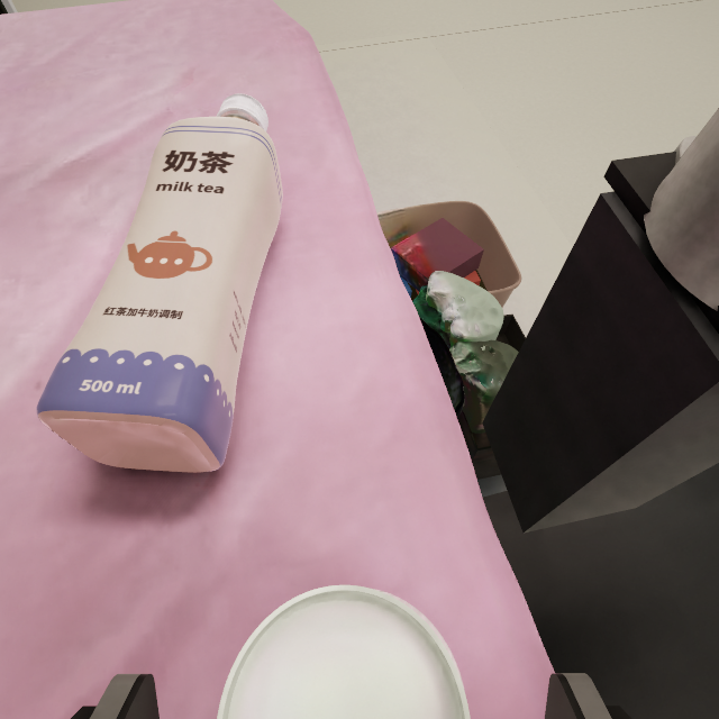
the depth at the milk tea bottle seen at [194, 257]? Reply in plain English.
The depth at the milk tea bottle seen at [194, 257] is 205 millimeters.
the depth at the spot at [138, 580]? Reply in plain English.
The depth at the spot at [138, 580] is 191 millimeters.
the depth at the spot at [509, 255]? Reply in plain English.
The depth at the spot at [509, 255] is 908 millimeters.
